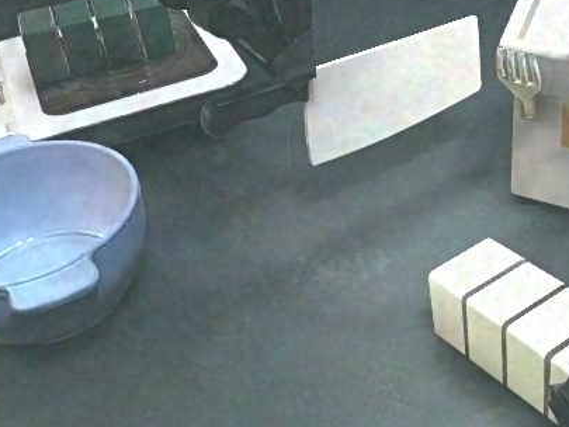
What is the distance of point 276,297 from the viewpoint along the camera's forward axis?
0.458m

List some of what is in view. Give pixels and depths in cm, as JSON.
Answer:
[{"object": "black handled knife", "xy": [367, 101], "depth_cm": 47.7}, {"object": "white block", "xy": [460, 290], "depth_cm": 38.6}, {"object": "blue-grey bowl", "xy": [6, 243], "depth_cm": 50.9}, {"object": "green sushi slice", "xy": [80, 48], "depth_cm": 59.2}, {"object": "white sushi slice", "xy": [527, 290], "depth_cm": 38.0}, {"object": "toy fork", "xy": [523, 90], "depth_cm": 43.2}]

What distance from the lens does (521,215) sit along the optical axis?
1.580 feet

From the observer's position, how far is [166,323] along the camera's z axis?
17.86 inches

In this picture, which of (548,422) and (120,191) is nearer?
(548,422)

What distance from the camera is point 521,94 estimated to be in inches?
17.27

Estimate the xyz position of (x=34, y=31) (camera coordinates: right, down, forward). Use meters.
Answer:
(-0.154, -0.112, 0.580)

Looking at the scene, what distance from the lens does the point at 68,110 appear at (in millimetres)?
572

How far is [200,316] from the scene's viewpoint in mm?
454

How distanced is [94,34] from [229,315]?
232 millimetres

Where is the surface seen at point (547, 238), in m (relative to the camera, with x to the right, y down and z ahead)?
(0.134, 0.012, 0.464)

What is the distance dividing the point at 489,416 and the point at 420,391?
0.032m

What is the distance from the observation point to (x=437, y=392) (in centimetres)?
39.3

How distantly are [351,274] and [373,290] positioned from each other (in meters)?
0.017

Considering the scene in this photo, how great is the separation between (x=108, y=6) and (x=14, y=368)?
0.256m

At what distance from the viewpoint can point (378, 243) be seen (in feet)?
1.575

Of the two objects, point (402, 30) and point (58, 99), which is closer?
point (58, 99)

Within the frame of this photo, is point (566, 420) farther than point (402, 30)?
No
